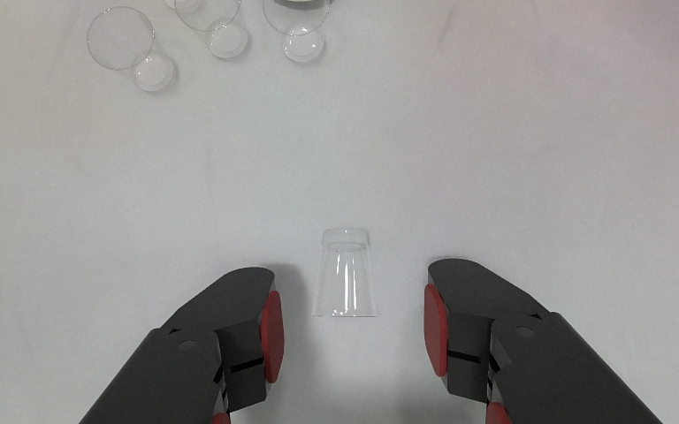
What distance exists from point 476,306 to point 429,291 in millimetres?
24

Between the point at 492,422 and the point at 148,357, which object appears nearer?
the point at 492,422

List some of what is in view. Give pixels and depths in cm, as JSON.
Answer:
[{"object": "clear shot glass", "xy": [346, 287], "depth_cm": 22.2}]

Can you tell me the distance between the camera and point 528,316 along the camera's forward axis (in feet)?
0.526

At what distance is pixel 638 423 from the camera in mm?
113

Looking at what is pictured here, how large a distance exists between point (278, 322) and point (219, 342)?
0.112ft

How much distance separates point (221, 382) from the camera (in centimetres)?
15.8

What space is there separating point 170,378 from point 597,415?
11.9 centimetres

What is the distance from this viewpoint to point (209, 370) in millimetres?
147

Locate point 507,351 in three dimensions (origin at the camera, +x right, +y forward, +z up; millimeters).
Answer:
(53, 142, -44)

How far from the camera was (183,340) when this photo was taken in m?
0.157

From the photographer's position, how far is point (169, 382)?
13.6 cm

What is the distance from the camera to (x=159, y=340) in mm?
158

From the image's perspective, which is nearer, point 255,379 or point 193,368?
point 193,368

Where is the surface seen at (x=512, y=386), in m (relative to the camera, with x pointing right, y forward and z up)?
(0.048, 0.127, -0.049)

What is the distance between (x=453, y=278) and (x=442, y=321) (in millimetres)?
25

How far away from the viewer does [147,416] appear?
0.404ft
